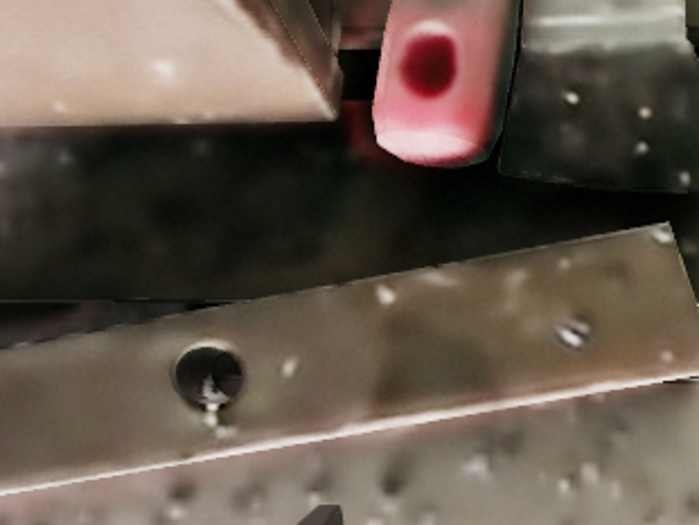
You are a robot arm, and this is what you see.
**What depth would a depth sensor at the camera report for the metal bar at <603, 300>?
1. 85mm 2. 51mm 3. 142mm 4. 237mm**
3

**How far apart are pixel <122, 120> and the metal bar at <603, 300> in real space, point to point?
1. 59mm 2. 214mm 3. 112mm 4. 31mm**
3

**which is nearer, pixel <510, 305> or pixel <122, 120>
1. pixel <122, 120> 2. pixel <510, 305>**
2

**Out of pixel <321, 165> and pixel <282, 424>, which one is the farther away?
1. pixel <321, 165> 2. pixel <282, 424>**
1

**Depth estimate for pixel <48, 406>, please.
1. 173mm 2. 106mm**
1

